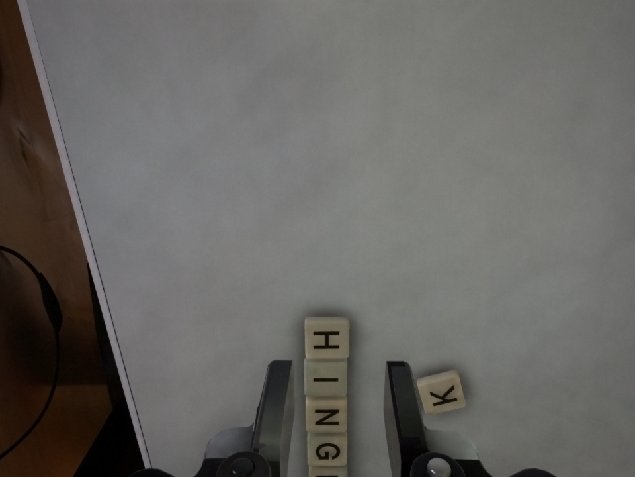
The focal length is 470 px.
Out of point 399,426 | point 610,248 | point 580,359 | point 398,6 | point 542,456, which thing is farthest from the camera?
point 542,456

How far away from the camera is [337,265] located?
18.9cm

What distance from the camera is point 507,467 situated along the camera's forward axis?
23.0cm

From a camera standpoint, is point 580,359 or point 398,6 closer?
point 398,6

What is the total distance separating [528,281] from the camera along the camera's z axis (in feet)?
0.62

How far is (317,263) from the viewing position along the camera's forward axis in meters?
0.19

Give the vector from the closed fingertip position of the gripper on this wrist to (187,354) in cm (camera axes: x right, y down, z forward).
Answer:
(-6.4, 0.6, 5.9)

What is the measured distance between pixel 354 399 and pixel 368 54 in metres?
0.15

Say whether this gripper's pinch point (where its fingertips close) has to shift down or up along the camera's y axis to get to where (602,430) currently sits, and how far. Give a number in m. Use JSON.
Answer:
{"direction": "down", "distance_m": 0.049}

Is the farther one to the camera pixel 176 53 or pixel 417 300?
pixel 417 300

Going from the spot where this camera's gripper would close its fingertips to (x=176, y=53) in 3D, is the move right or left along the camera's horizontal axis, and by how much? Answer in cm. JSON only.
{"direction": "left", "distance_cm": 5.5}

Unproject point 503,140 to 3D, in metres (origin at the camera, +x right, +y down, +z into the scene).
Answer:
(0.069, -0.036, 0.169)

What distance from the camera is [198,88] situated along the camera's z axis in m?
0.17

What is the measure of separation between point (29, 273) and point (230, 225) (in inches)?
34.00

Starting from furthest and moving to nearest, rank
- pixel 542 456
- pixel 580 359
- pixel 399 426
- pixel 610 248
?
pixel 542 456 > pixel 580 359 > pixel 610 248 > pixel 399 426

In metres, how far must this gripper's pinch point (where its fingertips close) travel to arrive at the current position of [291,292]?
0.06

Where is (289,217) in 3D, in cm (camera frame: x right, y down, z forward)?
(-1.1, -0.8, 18.2)

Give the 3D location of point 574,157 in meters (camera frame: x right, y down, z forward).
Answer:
(0.097, -0.030, 0.171)

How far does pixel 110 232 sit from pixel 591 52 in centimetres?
18.8

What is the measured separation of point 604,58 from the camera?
0.517 ft

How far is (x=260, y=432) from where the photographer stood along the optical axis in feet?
0.38

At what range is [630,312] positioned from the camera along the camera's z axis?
0.20 metres

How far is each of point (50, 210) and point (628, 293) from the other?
88.4 centimetres

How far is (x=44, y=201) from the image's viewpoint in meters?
0.83

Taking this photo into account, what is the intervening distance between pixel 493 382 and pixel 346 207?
10.9cm

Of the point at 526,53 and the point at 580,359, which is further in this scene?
the point at 580,359

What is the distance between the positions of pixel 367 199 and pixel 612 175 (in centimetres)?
9.4
